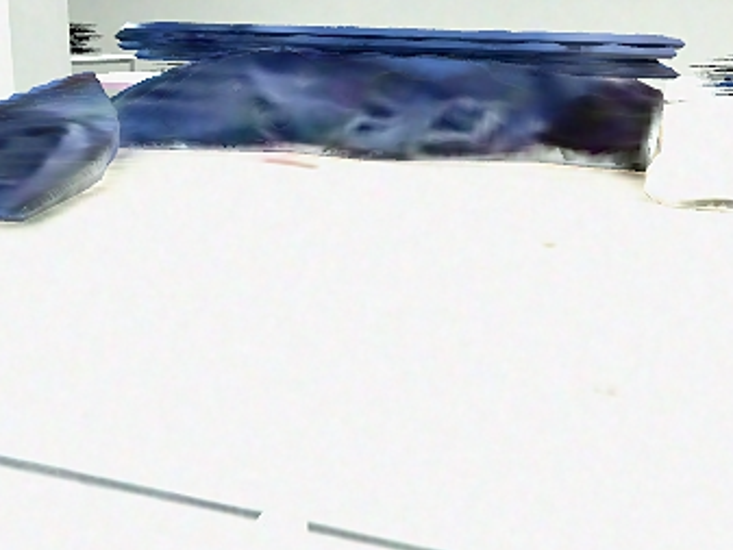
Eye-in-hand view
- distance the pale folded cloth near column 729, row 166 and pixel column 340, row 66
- I'd say 0.62 m.
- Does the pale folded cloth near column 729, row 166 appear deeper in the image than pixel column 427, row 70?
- no
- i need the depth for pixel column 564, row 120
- Depth: 1.41 m.
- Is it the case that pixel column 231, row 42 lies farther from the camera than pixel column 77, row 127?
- yes
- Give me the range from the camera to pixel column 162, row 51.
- Roughly 1.67 m.
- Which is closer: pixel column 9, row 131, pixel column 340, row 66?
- Pixel column 9, row 131 sits closer.
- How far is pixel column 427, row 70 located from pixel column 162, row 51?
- It's about 0.51 m.
